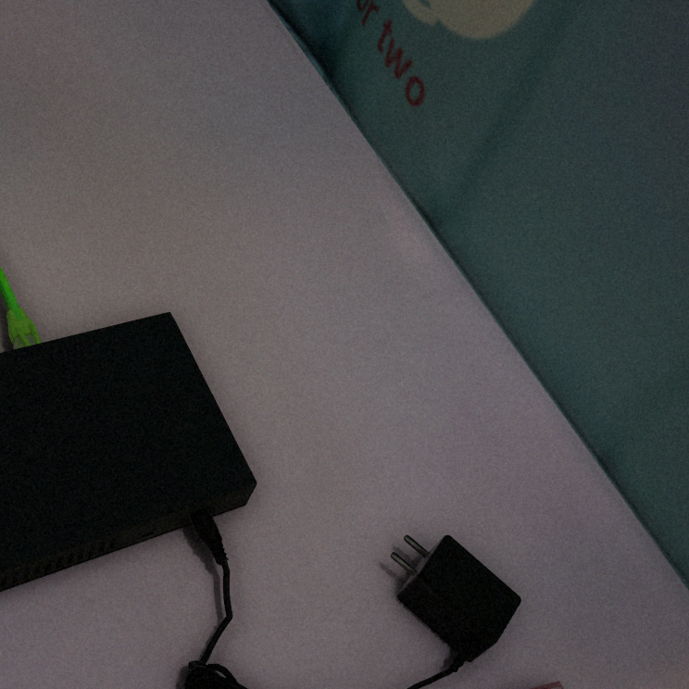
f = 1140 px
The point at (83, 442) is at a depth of 51.4 centimetres.
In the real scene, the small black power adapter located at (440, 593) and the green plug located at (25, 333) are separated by 23.0 centimetres, point to point.
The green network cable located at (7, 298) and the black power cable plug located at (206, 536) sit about 15.1 centimetres from each other.
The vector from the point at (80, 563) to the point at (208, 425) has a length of 8.7 centimetres.
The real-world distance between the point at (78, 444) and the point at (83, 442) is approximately 0.3 centimetres.
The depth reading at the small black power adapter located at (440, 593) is 53.0 centimetres.
